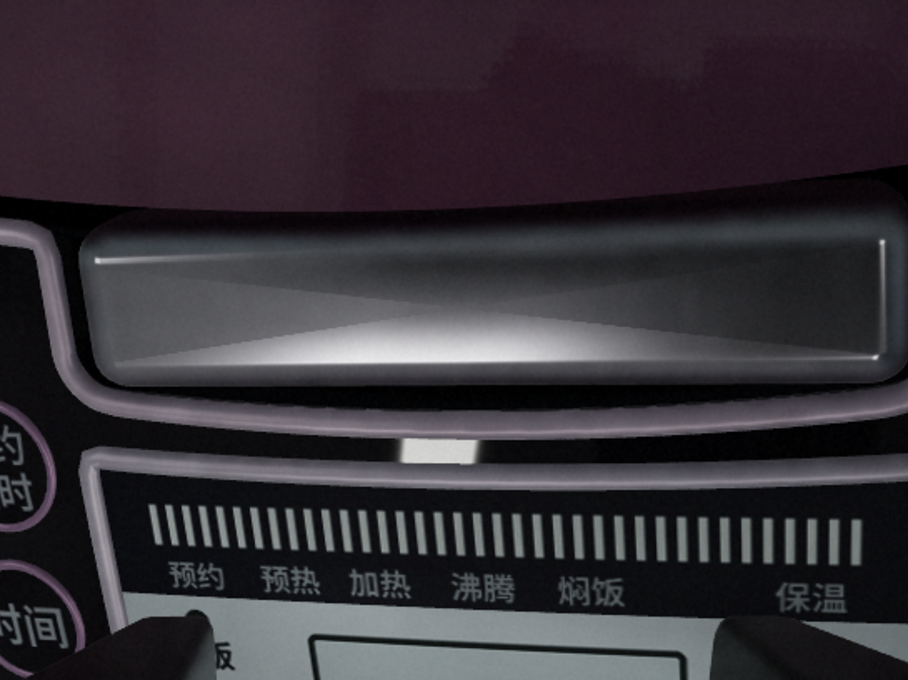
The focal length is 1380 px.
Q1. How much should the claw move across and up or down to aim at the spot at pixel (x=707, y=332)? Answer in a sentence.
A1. Move the gripper 2.6 centimeters to the right and 0.3 centimeters up.

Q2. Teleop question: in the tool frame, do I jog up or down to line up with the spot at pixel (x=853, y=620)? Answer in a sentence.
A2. In the tool frame, pointing straight at the spot at pixel (x=853, y=620) requires the gripper to move down.

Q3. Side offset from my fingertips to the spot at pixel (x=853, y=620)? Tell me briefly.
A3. 4.2 centimeters to the right, roughly.

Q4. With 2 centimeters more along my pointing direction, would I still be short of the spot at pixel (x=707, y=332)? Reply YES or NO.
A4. YES

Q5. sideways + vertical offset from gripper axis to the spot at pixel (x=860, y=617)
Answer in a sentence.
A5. In gripper coordinates, pointing the fingers straight at the spot at pixel (x=860, y=617) calls for a shift of 4.2 centimeters to the right and 2.5 centimeters down.

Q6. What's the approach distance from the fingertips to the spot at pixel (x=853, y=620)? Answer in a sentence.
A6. The spot at pixel (x=853, y=620) is 4.5 centimeters ahead.

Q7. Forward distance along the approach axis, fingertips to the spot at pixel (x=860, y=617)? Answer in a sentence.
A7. It's 4.5 centimeters.

